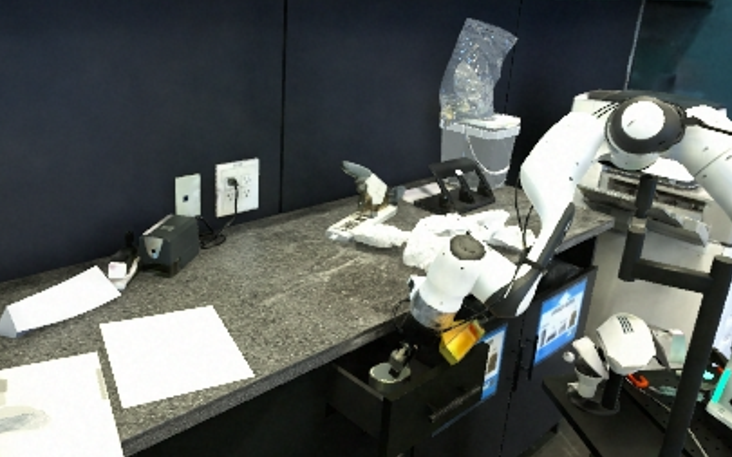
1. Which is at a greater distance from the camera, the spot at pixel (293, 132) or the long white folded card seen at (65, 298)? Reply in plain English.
Looks like the spot at pixel (293, 132).
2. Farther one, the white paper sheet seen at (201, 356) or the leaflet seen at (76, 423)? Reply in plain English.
Farther: the white paper sheet
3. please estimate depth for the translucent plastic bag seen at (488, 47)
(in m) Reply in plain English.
That's 2.11 m.
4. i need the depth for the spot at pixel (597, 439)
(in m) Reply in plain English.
Around 1.16 m.
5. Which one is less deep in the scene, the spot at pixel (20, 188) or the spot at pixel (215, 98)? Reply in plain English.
the spot at pixel (20, 188)
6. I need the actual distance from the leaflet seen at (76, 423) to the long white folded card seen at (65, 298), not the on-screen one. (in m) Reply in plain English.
Best guess: 0.36 m.
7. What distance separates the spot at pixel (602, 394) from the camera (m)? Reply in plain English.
It's roughly 1.24 m from the lens.
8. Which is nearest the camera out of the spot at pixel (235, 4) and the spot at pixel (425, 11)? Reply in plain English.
The spot at pixel (235, 4) sits closer.
